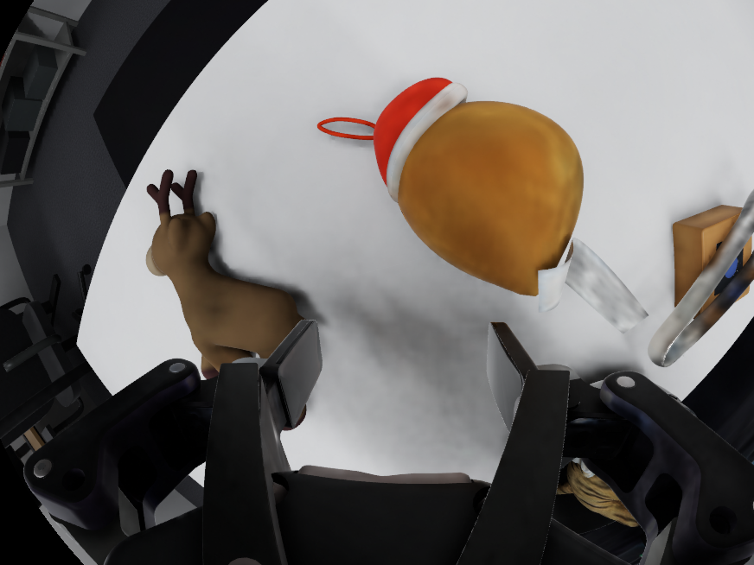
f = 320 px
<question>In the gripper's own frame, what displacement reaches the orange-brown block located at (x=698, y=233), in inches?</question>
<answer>right by 9.2in, up by 1.3in, forward by 3.1in</answer>
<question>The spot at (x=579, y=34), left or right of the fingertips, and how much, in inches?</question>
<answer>right by 5.4in</answer>
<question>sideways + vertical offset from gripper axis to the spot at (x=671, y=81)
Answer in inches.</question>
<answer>right by 9.4in, up by 6.7in</answer>
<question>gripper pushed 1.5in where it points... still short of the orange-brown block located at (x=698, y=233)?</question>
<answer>yes</answer>
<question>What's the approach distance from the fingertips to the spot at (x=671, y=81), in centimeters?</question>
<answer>11.5cm</answer>
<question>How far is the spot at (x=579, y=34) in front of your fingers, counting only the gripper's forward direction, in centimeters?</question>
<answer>11.6cm</answer>
